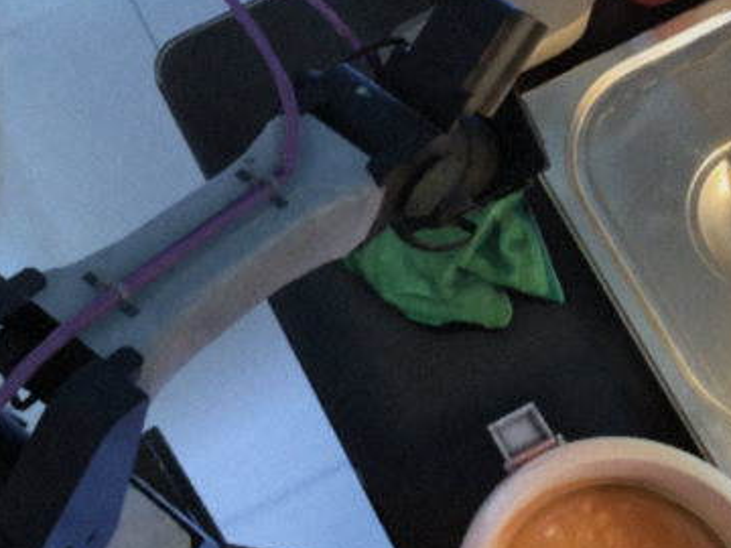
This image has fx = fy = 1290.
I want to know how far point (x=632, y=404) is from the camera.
35.9 inches
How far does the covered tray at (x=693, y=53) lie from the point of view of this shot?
37.5 inches
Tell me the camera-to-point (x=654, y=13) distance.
38.7 inches
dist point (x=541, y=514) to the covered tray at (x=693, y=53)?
14.1 inches
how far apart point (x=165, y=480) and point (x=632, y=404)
13.1 inches
